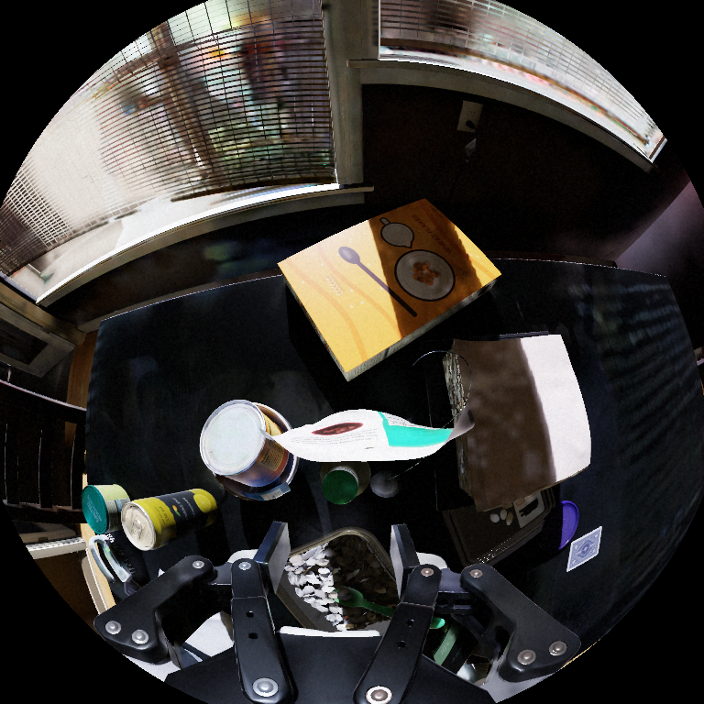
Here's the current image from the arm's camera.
Question: How far should the end effector advance along its axis to be level with the tall drink can near (144, 527)? Give it in m. Just the number.
Answer: 0.049

Question: How far should the end effector advance along its axis to be level with the purple round lid near (559, 522)? Give it in m. Just the number.
Answer: 0.150

Question: How far should the end effector advance along its axis to be level with the yellow-orange box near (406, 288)? Give it in m. Just the number.
Answer: 0.209

